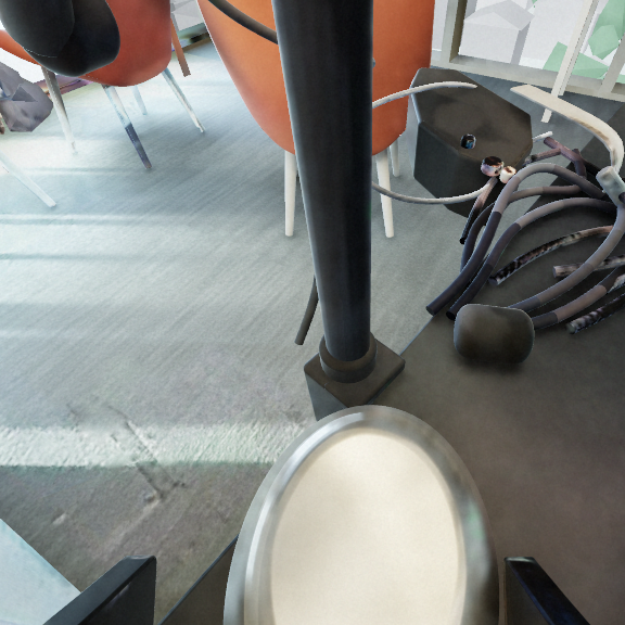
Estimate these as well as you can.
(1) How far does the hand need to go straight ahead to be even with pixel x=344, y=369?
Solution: 0.050 metres
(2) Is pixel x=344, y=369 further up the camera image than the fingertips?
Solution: yes
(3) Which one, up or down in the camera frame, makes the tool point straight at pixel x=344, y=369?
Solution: up
